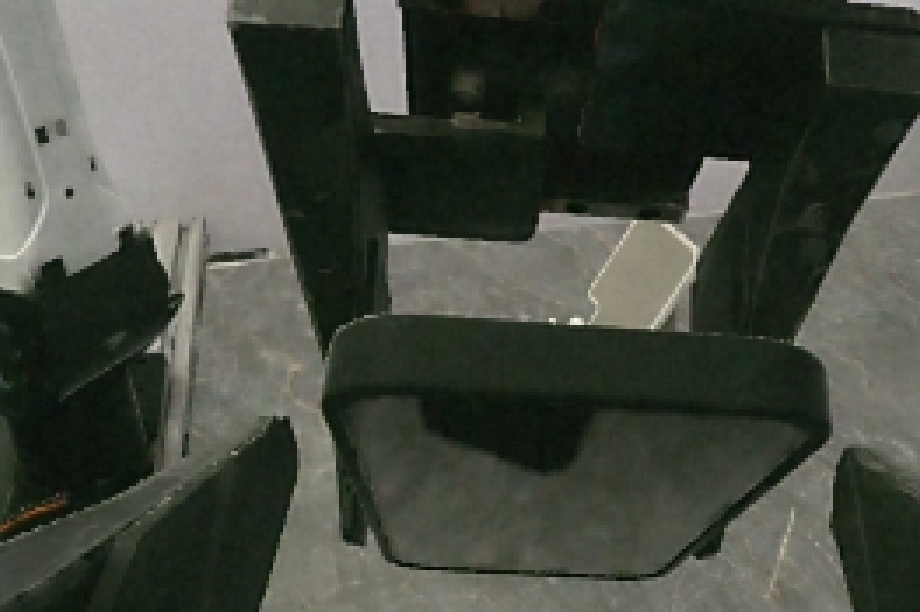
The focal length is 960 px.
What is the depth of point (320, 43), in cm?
16.5
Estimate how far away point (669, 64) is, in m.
0.188
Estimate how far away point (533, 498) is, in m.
0.182
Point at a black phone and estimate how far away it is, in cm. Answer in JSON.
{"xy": [425, 431], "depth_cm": 14.6}
